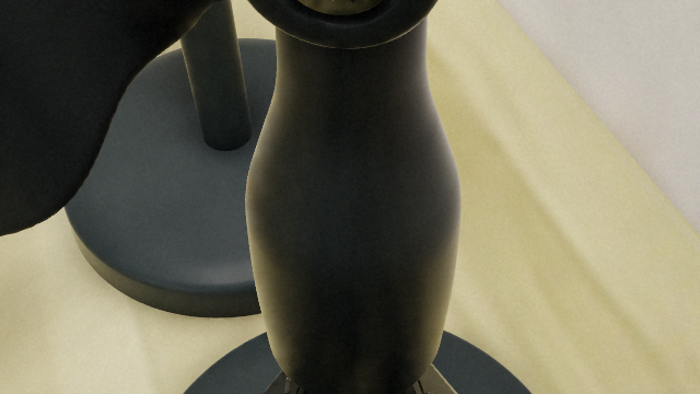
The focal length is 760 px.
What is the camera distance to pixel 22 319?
23.2cm

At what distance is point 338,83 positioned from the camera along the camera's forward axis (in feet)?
0.200

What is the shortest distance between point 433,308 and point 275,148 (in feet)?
0.092

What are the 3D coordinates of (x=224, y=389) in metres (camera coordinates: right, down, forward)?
(-0.033, 0.050, 0.198)

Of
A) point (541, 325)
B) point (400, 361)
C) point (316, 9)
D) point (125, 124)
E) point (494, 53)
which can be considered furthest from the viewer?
point (494, 53)

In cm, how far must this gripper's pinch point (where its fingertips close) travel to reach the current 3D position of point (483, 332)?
9.1

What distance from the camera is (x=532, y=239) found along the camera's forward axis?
0.248 metres

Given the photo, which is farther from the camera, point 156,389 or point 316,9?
point 156,389

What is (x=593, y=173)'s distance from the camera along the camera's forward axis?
0.265 m

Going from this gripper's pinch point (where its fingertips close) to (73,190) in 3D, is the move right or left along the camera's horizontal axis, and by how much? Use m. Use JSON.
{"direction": "left", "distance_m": 0.025}

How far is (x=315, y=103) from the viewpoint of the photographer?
0.064 meters

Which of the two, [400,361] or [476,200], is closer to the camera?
[400,361]

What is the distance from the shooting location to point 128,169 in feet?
0.798

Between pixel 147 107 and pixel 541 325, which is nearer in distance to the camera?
pixel 541 325

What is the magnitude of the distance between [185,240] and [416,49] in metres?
0.175

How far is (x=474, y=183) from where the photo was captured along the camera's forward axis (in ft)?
0.863

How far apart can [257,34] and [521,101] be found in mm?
111

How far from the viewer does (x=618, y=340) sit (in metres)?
0.225

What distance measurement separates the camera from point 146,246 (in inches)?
8.92

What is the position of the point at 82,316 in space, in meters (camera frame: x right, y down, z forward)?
(-0.082, 0.037, 0.232)

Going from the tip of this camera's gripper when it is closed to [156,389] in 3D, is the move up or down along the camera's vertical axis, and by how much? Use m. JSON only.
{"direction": "down", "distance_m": 0.028}

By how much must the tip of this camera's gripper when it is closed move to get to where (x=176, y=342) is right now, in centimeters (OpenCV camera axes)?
(-5.3, 1.6, 8.0)

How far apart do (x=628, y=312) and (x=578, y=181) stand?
0.171 ft

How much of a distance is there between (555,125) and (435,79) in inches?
1.93

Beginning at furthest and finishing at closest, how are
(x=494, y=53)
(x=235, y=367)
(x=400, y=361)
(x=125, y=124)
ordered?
(x=494, y=53), (x=125, y=124), (x=235, y=367), (x=400, y=361)

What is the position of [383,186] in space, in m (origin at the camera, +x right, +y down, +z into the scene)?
(0.003, -0.001, 0.069)

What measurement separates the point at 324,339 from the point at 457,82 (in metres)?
0.223
